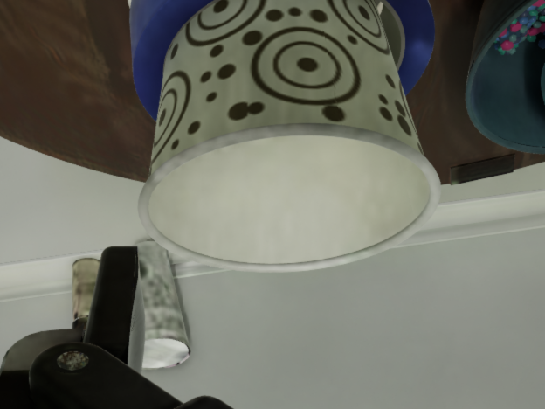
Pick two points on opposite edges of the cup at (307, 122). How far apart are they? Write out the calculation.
Physical size ≈ 7.5 cm
Edges: (146, 181), (402, 88)
Size in pixels = √((402 - 146)² + (181 - 88)²) = 272 px
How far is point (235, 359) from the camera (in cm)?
106.1
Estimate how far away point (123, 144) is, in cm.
57.6
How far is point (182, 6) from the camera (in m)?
0.234
